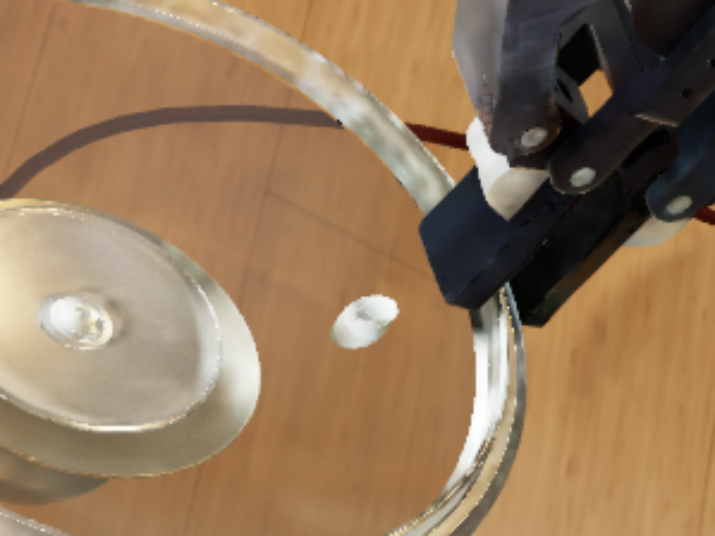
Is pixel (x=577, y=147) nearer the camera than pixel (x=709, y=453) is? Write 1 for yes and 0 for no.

1

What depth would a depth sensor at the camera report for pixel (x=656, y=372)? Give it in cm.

about 297.9 cm

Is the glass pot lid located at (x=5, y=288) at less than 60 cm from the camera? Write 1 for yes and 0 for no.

0

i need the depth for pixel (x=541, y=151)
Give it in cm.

about 108.8 cm

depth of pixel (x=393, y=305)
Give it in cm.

about 111.6 cm

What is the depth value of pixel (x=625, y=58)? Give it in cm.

about 107.6 cm

